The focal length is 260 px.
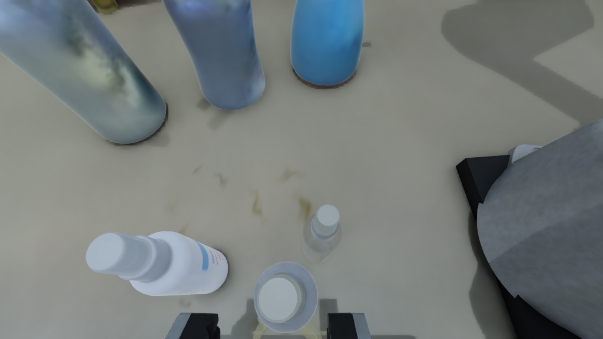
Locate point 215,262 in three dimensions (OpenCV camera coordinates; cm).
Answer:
(-6.6, 7.1, 19.8)

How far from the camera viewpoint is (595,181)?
0.507 ft

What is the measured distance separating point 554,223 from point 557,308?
68 mm

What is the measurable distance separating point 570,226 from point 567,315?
75mm

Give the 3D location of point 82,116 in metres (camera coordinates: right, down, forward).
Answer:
(-0.208, -0.051, 0.247)

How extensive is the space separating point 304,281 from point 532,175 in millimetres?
201

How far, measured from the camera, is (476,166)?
253 mm

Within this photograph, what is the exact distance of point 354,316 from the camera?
10.2cm

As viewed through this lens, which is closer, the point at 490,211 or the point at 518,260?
the point at 518,260

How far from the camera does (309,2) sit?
24.3 cm

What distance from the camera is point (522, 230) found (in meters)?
0.195

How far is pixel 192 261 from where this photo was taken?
0.157 m

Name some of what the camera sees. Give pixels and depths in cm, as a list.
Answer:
- small white spray bottle (192,269): 15.8 cm
- blue spray bottle (321,63): 28.5 cm

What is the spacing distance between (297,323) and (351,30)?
25.9 centimetres

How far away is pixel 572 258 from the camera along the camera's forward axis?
0.165m

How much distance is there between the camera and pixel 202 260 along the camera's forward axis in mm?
174

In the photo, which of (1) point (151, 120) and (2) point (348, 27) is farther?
(1) point (151, 120)

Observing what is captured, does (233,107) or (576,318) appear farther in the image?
(233,107)
